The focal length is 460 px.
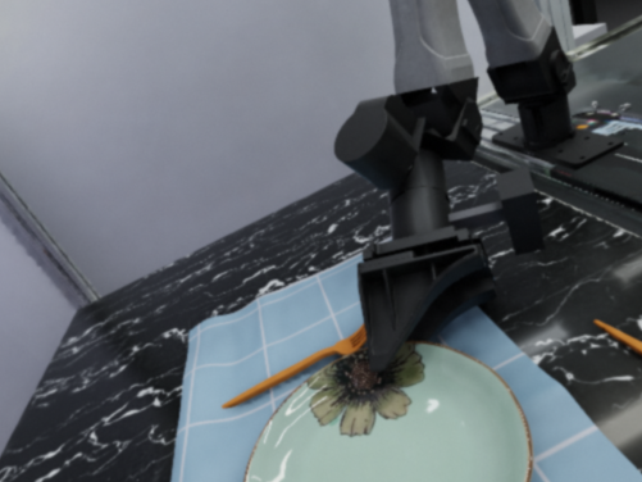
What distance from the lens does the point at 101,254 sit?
91.1cm

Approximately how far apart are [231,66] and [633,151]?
644 mm

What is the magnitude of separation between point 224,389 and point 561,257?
35.6cm

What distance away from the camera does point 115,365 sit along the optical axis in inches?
24.24

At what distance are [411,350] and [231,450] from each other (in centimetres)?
17.3

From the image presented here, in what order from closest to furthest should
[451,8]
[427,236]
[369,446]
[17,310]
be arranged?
[369,446] → [427,236] → [451,8] → [17,310]

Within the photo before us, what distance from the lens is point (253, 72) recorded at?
84.6 cm

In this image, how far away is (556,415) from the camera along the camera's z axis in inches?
11.77

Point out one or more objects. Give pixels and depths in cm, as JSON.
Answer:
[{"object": "orange fork", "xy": [345, 348], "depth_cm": 44.5}]

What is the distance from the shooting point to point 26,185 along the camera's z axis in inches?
32.97

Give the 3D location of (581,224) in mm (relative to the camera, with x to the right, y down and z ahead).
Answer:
(267, -16, 464)

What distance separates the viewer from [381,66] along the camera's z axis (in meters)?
0.89

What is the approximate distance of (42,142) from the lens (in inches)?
32.20

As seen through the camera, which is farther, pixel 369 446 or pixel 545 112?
pixel 545 112

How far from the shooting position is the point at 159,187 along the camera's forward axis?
0.89 meters

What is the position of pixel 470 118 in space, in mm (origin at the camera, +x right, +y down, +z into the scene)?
(142, -116, 434)

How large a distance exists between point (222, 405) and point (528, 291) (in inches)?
12.08

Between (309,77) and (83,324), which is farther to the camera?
(309,77)
